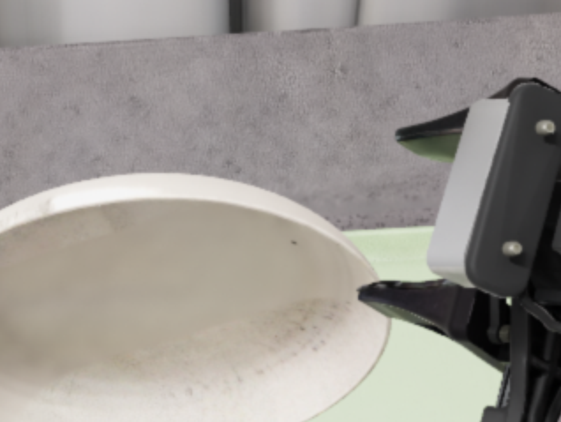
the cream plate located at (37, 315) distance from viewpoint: 1.7 metres.
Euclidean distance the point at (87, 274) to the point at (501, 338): 0.2 metres.
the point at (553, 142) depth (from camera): 1.5 metres.
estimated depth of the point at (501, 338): 1.5 metres.
